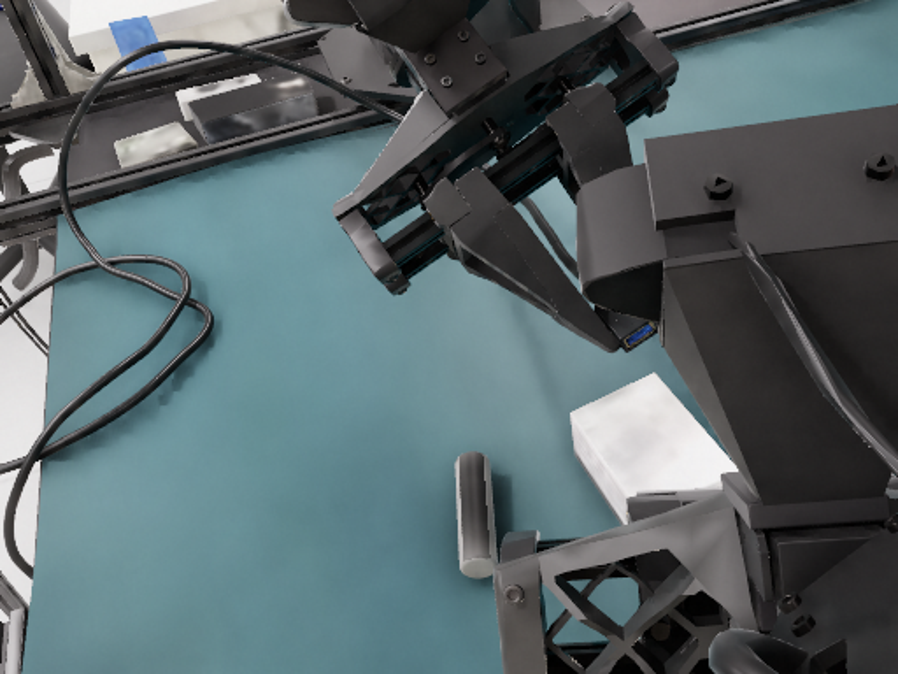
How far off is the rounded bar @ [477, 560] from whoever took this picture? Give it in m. About 0.38 meters.
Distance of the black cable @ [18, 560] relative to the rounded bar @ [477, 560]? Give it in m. About 0.27 meters.
